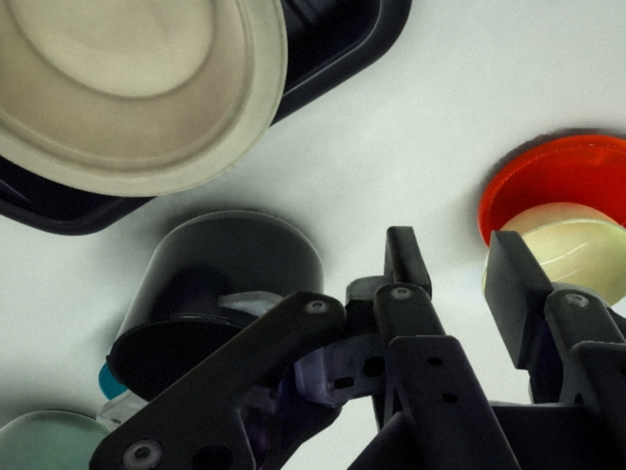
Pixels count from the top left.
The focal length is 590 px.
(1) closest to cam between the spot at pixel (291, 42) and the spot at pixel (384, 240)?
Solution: The spot at pixel (291, 42)
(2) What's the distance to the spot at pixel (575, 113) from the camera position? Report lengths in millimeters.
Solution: 287 mm
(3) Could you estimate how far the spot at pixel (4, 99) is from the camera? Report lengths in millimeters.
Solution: 264 mm
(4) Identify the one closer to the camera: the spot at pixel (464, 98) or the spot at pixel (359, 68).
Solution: The spot at pixel (359, 68)
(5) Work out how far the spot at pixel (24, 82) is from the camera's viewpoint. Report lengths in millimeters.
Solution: 270 mm
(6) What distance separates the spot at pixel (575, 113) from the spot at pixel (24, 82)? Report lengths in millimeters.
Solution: 263 mm
